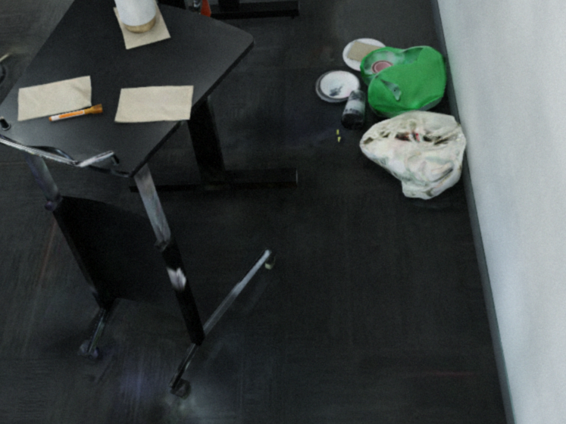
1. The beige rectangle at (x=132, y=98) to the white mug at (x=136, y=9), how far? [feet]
approx. 0.8 feet
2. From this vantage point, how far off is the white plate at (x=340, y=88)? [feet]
approx. 10.0 feet
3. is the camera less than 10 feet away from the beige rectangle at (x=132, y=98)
yes
